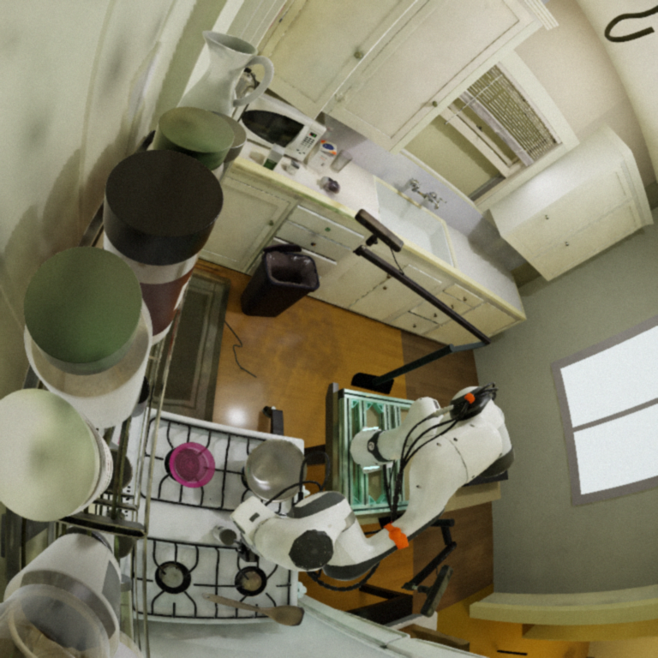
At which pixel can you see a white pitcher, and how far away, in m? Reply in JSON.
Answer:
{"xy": [216, 97], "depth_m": 0.181}

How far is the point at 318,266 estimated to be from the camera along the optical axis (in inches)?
83.52

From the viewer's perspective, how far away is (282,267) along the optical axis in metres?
1.972

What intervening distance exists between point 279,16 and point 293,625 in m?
2.194

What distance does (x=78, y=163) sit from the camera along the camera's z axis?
126 mm

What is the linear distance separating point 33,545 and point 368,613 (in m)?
1.815

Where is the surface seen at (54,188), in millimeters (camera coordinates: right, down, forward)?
(-130, -66, 110)

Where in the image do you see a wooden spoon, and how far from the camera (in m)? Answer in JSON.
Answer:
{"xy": [284, 615], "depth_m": 0.706}

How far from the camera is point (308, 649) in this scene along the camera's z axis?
23.56 inches

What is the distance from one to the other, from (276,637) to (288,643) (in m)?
0.055

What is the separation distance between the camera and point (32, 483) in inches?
2.48

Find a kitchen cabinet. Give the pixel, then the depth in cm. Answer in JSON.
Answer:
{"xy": [360, 281], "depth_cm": 232.9}

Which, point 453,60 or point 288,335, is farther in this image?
point 288,335

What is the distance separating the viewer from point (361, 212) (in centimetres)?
93.7

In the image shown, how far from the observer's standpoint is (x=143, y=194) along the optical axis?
0.104m

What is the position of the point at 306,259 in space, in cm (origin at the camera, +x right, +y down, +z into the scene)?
(-14.0, -42.9, 201.7)

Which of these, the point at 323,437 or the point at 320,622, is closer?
the point at 320,622

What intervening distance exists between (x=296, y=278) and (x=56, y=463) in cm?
204.6

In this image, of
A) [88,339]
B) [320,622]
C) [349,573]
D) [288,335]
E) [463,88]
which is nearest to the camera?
[88,339]

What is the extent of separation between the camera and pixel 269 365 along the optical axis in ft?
6.949
